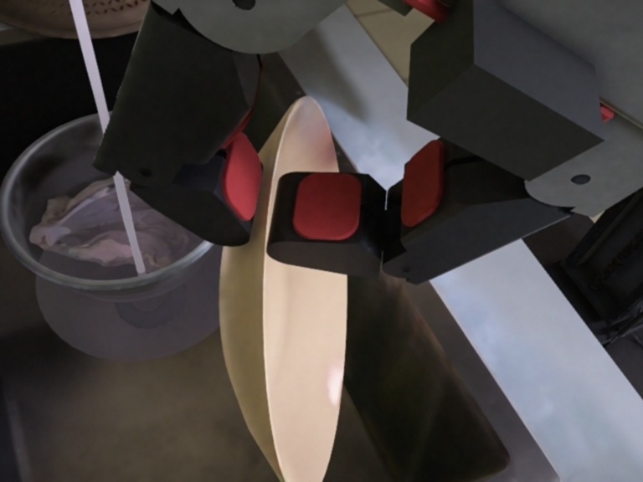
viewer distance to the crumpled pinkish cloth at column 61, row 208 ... 67.5 cm
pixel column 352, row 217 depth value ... 25.3 cm
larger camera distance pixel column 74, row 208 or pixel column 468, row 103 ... pixel column 74, row 208
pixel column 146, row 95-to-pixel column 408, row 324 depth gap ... 31.4 cm
